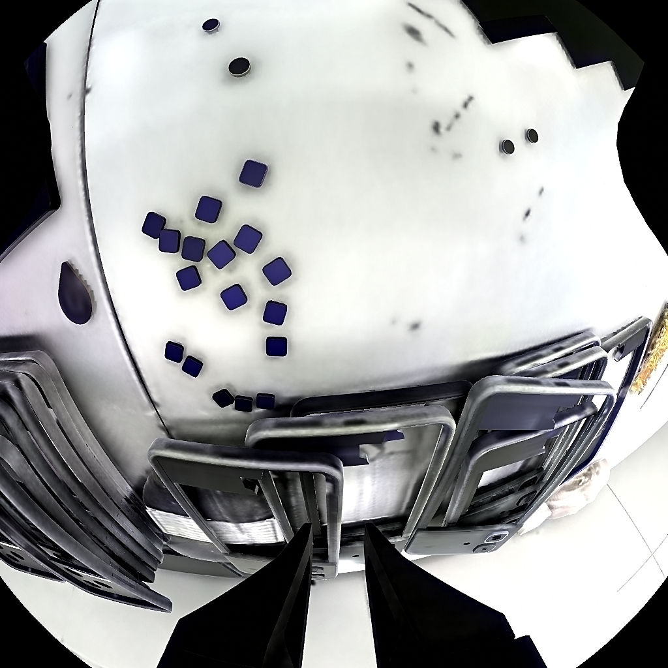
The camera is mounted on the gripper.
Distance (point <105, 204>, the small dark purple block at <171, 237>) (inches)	1.2
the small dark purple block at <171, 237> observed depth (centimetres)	7.3
